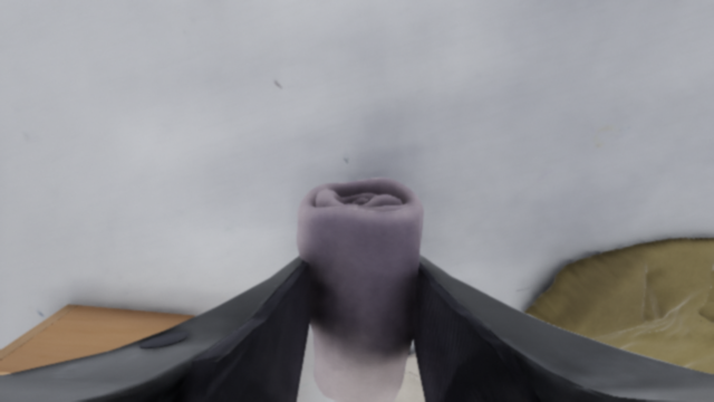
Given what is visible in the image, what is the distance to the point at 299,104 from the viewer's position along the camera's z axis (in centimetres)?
13.6

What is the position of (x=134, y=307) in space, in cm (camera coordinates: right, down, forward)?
(-15.8, 7.6, 18.4)

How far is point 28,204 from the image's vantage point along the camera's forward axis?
6.06 inches

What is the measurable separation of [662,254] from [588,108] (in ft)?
0.37

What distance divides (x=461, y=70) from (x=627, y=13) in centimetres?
8.0

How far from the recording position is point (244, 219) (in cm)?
16.0

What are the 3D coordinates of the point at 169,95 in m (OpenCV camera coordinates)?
(-0.097, -0.054, 0.133)

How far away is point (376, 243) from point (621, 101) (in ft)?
0.53

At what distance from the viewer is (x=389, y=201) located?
3.48 inches

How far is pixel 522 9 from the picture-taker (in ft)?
0.40

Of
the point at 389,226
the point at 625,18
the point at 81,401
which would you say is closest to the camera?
the point at 81,401

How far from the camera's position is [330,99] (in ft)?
0.44

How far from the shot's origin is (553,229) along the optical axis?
0.546 feet

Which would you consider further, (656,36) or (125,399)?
(656,36)

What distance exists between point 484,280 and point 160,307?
230 mm

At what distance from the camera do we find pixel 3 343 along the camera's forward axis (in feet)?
0.64

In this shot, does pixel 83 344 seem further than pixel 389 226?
Yes
